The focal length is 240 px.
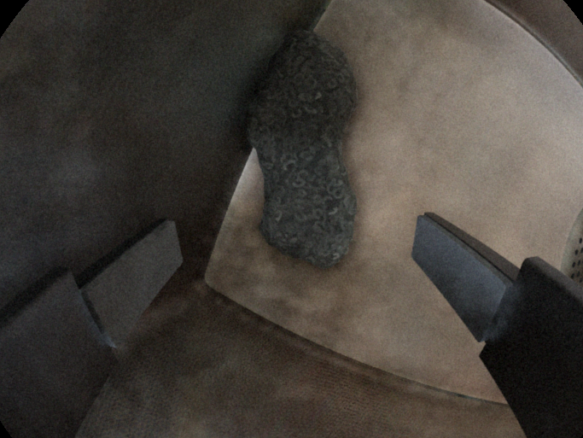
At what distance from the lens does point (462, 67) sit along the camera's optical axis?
0.117 metres

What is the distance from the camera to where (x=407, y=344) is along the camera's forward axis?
150mm

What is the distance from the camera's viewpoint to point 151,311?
12.5 cm

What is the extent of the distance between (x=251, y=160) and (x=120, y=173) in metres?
0.092

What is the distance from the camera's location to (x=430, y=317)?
0.144m

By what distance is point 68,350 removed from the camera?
0.099ft

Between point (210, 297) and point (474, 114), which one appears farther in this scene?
point (210, 297)

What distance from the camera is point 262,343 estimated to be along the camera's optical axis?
0.151 meters

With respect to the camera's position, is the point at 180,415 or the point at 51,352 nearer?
the point at 51,352

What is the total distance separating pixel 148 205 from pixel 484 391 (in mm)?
308

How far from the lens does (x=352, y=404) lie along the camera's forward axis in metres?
0.123

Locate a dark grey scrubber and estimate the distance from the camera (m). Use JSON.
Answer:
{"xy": [304, 156], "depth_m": 0.118}

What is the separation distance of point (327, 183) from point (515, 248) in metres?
0.151

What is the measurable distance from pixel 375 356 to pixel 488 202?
139 mm

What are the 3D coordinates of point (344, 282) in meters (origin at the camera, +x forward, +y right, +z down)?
(0.154, 0.035, 0.042)

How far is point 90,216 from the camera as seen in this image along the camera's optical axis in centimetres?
6.7

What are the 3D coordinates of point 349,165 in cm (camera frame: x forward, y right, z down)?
(14.4, 3.5, -3.3)

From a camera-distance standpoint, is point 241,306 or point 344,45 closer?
point 344,45
